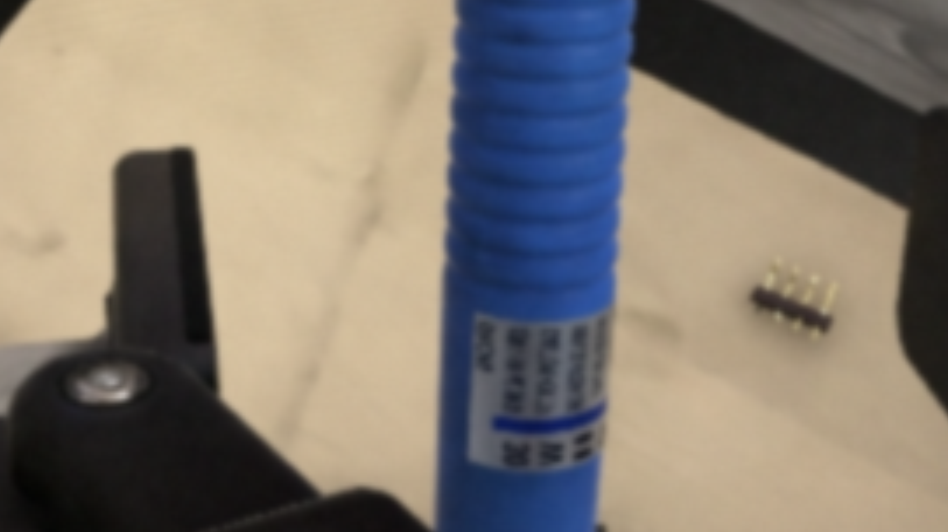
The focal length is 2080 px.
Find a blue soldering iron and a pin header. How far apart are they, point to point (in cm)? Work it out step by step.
Blue soldering iron: at (501, 201), depth: about 19.3 cm
Pin header: at (760, 295), depth: about 35.3 cm
Offset in the image plane: about 7.1 cm
Depth offset = 35.3 - 19.3 = 16.0 cm
Total distance = sqrt(offset in the image plane^2 + depth offset^2) = sqrt(7.1^2 + 16.0^2) = 17.5 cm
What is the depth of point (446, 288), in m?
0.203
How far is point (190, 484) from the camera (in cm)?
11.0
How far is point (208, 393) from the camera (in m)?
0.120
